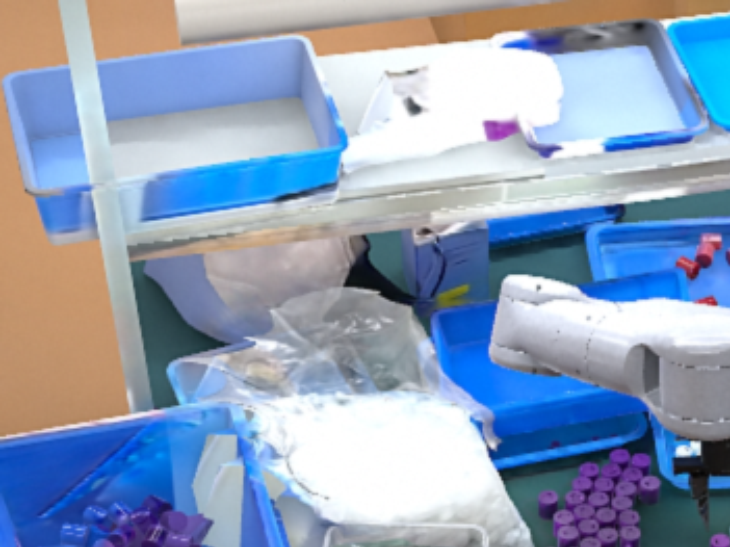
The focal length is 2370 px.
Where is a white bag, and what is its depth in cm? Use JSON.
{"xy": [496, 90], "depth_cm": 312.1}
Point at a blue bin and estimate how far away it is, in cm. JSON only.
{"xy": [25, 92], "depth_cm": 308.3}
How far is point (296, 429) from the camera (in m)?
3.14
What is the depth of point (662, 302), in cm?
300.8
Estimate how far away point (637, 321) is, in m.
2.76
